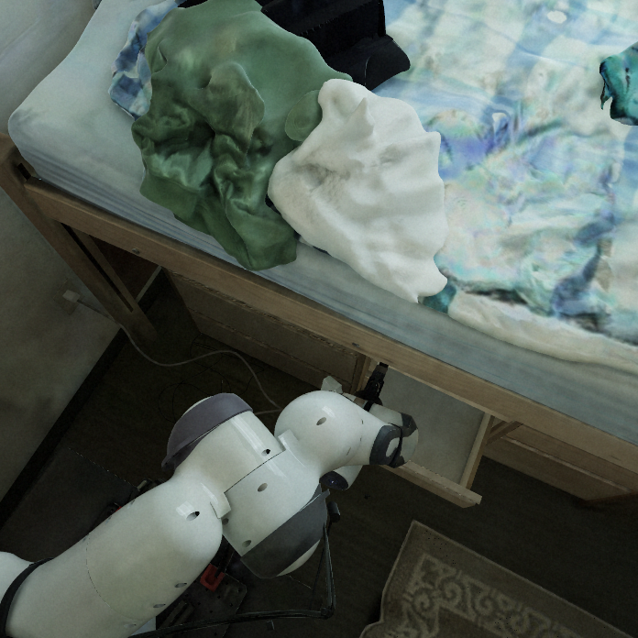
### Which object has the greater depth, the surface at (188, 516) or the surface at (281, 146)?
the surface at (281, 146)

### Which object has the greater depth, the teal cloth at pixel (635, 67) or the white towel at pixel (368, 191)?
the teal cloth

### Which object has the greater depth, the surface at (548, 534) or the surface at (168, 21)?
the surface at (548, 534)

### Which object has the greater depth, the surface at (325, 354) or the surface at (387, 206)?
the surface at (325, 354)

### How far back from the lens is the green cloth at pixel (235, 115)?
0.785 m

